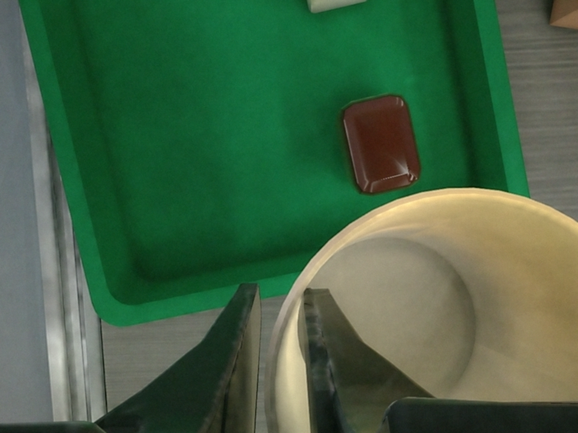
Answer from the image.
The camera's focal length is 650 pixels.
Query: Roughly how far is the dark reddish-brown block seen at (389, 156) from the surface at (529, 91) in the actual scene? In m, please.
Result: Roughly 0.127 meters.
Query: What's the camera's distance to the dark reddish-brown block seen at (389, 156)? In m, please.
Result: Roughly 0.341 meters.
Query: Could you estimate how far the surface at (210, 79) is from the camera? In m, please.
Result: Roughly 0.411 meters.
